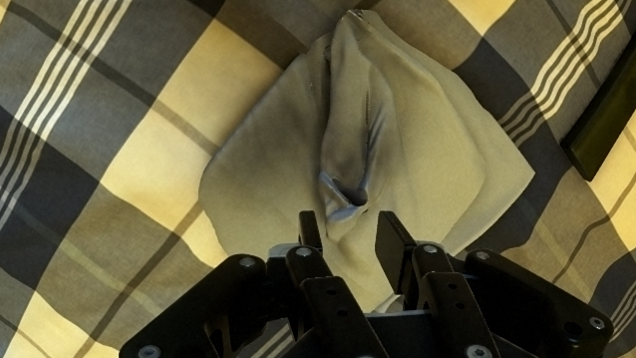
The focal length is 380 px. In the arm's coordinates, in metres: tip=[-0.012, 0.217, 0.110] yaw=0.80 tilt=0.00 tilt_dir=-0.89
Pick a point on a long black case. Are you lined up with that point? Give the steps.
Long black case: at (634, 79)
Where the gripper would land: (329, 187)
Error right in the image: about 0.317 m
Error up in the image: about 0.096 m
Image right, in the arm's axes = (cos(yaw), sin(yaw)) = (cos(0.80), sin(0.80)) = (0.697, 0.717)
Image up, in the arm's axes = (-sin(yaw), cos(yaw)) = (-0.717, 0.697)
Move = error right * image right + error up * image up = 0.317 * (0.697, 0.717) + 0.096 * (-0.717, 0.697) = (0.152, 0.294) m
New position = tip + move = (-0.012, 0.217) + (0.152, 0.294) = (0.140, 0.511) m
Distance to move = sqrt(0.152^2 + 0.294^2) = 0.331 m
Lined up (within 0.02 m)? 0.331 >= 0.02, so no
